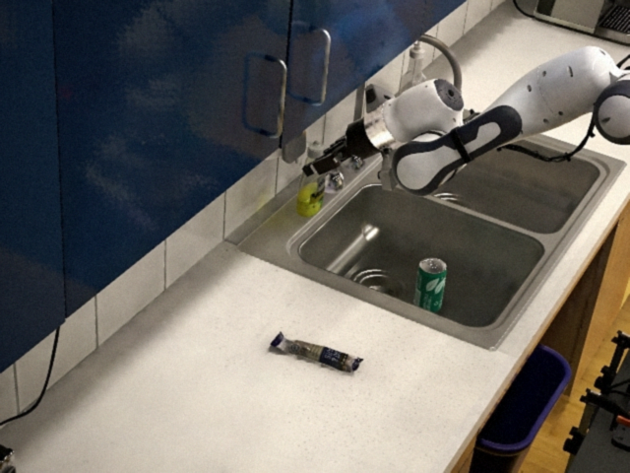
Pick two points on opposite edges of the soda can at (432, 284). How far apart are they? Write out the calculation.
True size ≈ 5.5 cm
Edges: (416, 282), (443, 286)
Size in the image = √((443 − 416)² + (286 − 282)²) = 27 px
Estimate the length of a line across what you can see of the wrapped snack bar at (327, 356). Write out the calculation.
True size ≈ 15.9 cm
Edges: (273, 339), (359, 367)
Size in the image = √((359 − 273)² + (367 − 339)²) = 90 px
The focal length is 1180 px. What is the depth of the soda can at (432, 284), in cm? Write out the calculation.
Depth = focal length × true size ÷ size in the image = 1180 × 5.5 ÷ 27 = 240.4 cm
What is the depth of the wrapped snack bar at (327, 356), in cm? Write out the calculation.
Depth = focal length × true size ÷ size in the image = 1180 × 15.9 ÷ 90 = 208.5 cm
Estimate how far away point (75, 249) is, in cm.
117.7
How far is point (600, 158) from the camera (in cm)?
274.4
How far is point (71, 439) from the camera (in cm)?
185.8
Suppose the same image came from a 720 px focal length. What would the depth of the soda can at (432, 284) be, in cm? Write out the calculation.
Depth = focal length × true size ÷ size in the image = 720 × 5.5 ÷ 27 = 146.7 cm
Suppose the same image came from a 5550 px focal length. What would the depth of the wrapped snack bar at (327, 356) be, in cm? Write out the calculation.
Depth = focal length × true size ÷ size in the image = 5550 × 15.9 ÷ 90 = 980.5 cm
